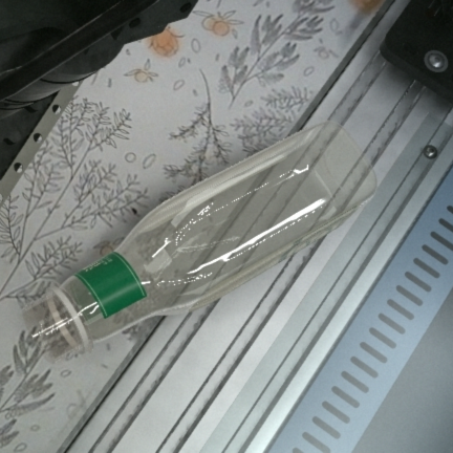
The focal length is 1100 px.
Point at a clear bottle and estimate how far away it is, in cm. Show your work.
Position in the image: (230, 217)
Edge pixels: (34, 343), (360, 149)
Size in pixels = √((360 − 34)² + (343 − 149)²) = 379 px
Actual size ≈ 21.2 cm
Depth = focal length × actual size / size in pixels = 1100 × 21.2 / 379 = 61.5 cm
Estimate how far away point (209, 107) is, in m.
0.685
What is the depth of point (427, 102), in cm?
70.8
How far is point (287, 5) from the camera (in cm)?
72.0
